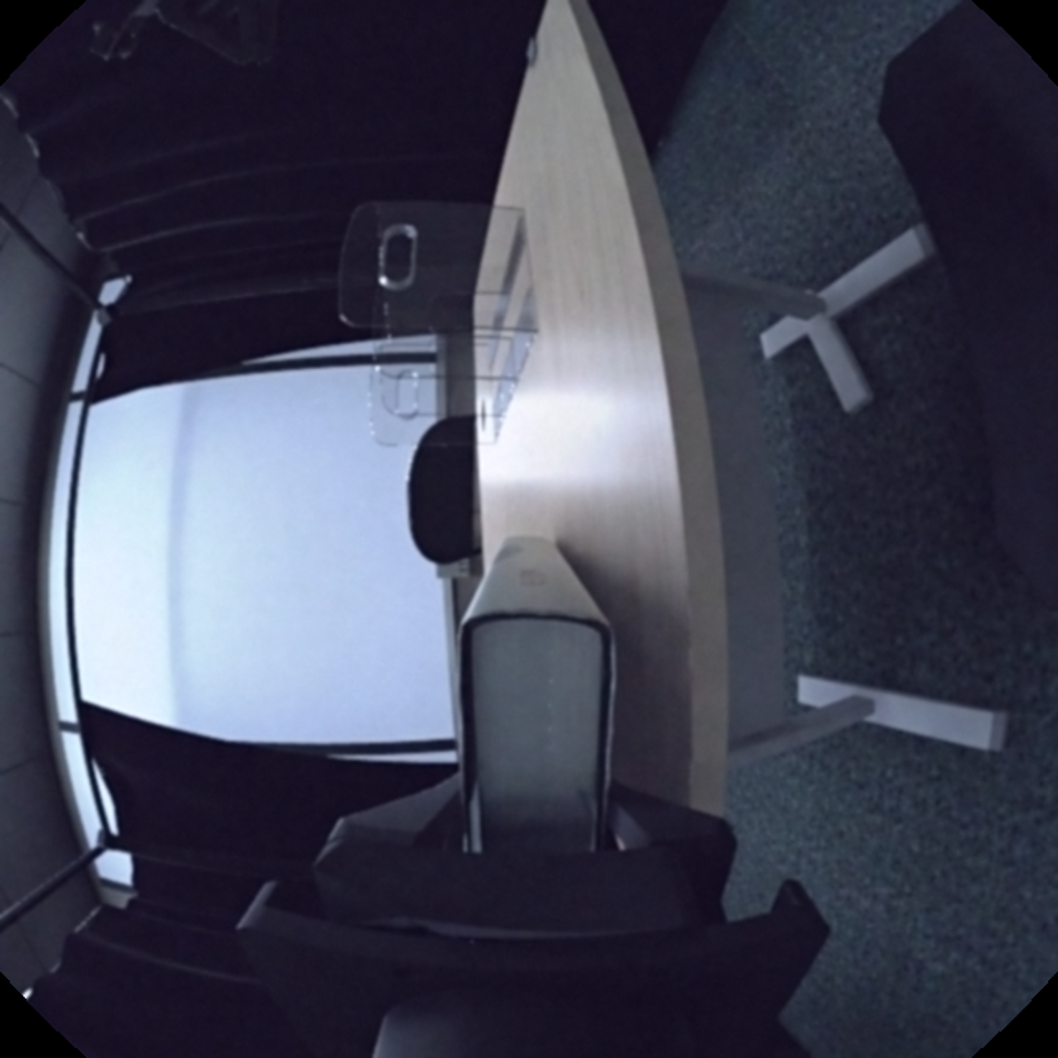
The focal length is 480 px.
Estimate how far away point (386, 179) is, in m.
1.273
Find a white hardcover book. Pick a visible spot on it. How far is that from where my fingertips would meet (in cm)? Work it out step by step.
Where the fingertips would meet: at (531, 783), depth ≈ 15.2 cm
White hardcover book: at (548, 800), depth ≈ 11.4 cm
Ahead = object depth - fingertip depth = 11.4 - 15.2 = -3.8 cm
Right of the fingertips ≈ 0.4 cm
Down from the fingertips ≈ -1.7 cm
Straight-line distance = √(ahead² + right² + down²) = √((-3.8)² + 0.4² + (-1.7)²) = 4.2 cm
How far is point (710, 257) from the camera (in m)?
1.061
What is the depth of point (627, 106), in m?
0.176
